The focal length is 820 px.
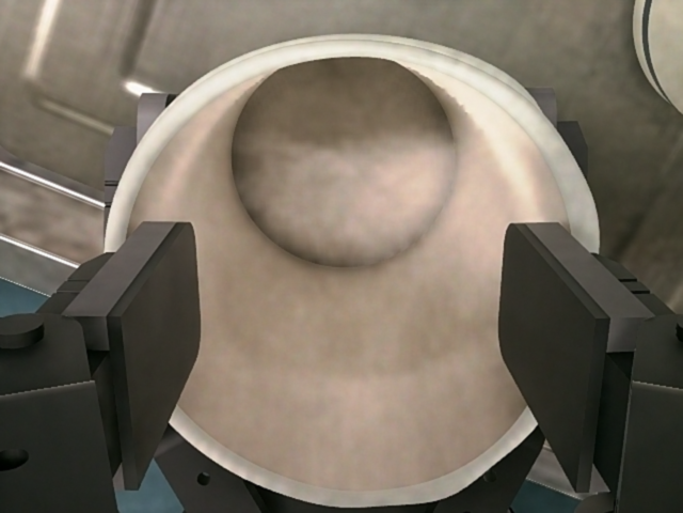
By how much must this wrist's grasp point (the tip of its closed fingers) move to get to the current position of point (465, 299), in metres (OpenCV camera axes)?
(0.024, 0.004, 0.046)

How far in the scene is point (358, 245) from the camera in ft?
0.68

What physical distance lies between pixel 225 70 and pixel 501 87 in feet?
0.12

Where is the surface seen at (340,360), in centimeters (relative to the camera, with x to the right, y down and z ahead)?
(0.0, 2.2, 17.1)

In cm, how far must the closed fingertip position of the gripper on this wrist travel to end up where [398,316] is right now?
6.2

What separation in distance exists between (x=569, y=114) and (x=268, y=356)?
0.10 m

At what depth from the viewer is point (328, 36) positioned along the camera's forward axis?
117mm

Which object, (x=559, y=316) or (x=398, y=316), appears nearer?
(x=559, y=316)

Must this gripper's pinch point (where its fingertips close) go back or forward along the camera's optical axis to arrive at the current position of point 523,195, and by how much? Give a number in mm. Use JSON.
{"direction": "forward", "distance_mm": 22}

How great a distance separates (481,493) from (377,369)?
0.03 meters

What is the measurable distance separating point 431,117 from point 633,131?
0.189ft

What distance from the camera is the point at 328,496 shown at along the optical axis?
5.29 inches

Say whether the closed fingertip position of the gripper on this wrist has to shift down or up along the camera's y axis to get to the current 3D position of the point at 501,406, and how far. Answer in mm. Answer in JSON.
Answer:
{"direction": "down", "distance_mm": 20}

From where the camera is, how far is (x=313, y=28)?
206 mm

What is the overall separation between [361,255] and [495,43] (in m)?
0.06

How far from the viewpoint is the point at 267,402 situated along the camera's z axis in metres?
0.15

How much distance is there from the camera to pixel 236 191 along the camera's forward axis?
20.1 cm

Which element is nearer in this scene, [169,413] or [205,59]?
[169,413]

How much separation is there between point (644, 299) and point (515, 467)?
59 millimetres

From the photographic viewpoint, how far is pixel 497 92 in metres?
0.11

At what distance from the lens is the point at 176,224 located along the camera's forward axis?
11.8cm

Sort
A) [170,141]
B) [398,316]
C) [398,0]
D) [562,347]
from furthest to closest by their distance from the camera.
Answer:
[398,0] > [398,316] > [170,141] > [562,347]

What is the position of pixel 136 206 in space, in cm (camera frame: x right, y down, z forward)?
(-3.1, -0.7, 12.3)

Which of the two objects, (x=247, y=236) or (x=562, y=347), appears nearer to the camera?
(x=562, y=347)

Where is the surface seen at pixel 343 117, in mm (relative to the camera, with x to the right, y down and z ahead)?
(0, -33, 196)

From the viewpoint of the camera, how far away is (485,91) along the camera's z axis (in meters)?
0.11

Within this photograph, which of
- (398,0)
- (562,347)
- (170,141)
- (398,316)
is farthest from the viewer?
(398,0)
